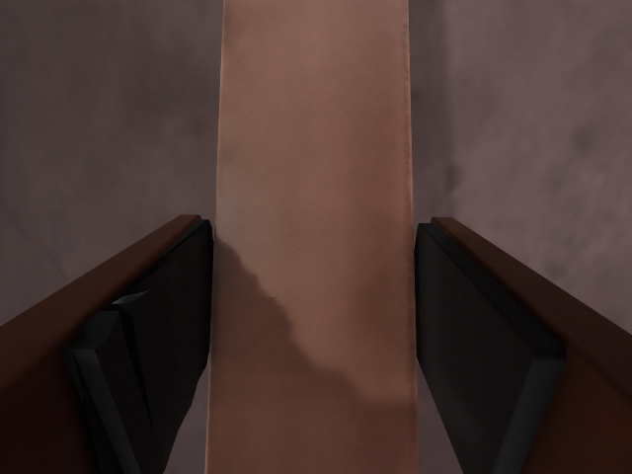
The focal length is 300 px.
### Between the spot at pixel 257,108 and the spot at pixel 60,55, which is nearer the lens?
the spot at pixel 257,108

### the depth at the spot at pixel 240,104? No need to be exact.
6 cm

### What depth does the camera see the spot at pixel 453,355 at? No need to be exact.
4 cm

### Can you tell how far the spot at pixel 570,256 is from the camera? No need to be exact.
16 cm

